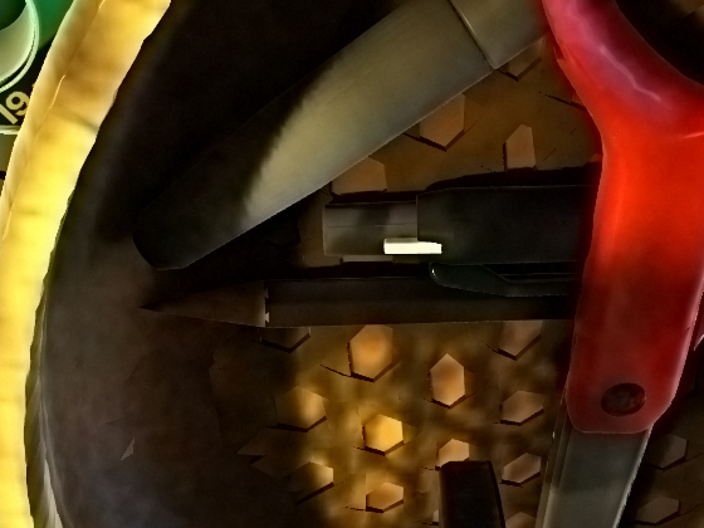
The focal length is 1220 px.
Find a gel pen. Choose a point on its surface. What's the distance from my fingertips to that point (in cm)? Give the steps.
Where the fingertips would meet: pixel (597, 523), depth ≈ 17.1 cm
Gel pen: pixel (454, 223), depth ≈ 16.6 cm
Ahead = object depth - fingertip depth = 16.6 - 17.1 = -0.5 cm
Right of the fingertips ≈ -2.0 cm
Down from the fingertips ≈ -4.1 cm
Total distance = √(ahead² + right² + down²) = √((-0.5)² + (-2.0)² + (-4.1)²) = 4.6 cm
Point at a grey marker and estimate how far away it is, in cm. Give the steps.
Location: (272, 148)
Edge pixels: (322, 62), (382, 146)
Size in pixels = √((382 - 322)² + (146 - 62)²) = 103 px
Real size ≈ 1.2 cm
Depth = focal length × real size / size in pixels = 1220 × 1.2 / 103 = 14.2 cm
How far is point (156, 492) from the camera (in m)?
0.197
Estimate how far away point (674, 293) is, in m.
0.165
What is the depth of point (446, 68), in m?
0.145
